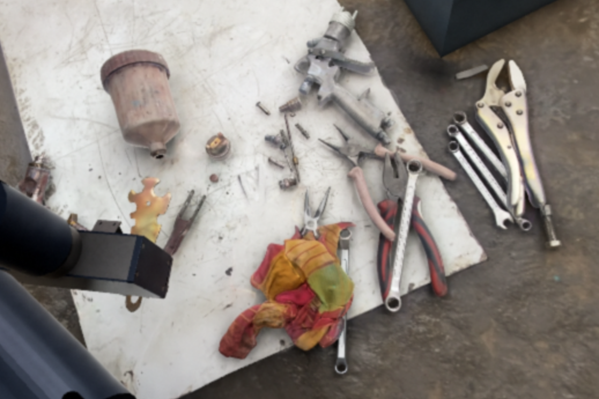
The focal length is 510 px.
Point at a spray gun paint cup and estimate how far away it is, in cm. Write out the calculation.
Position in the image: (159, 116)
Edges: (131, 64), (161, 158)
Size in the image = √((161 - 131)² + (158 - 64)²) = 99 px
Actual size ≈ 13.2 cm
Distance from the camera = focal length · actual size / size in the image = 510 · 13.2 / 99 = 68.0 cm
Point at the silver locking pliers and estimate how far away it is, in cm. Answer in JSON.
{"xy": [524, 175], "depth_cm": 63.6}
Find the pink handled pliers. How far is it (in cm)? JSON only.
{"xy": [357, 149], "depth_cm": 68.9}
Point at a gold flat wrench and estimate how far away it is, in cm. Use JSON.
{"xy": [147, 214], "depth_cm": 62.1}
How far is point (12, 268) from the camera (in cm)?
39.9
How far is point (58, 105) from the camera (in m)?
0.817
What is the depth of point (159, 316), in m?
0.695
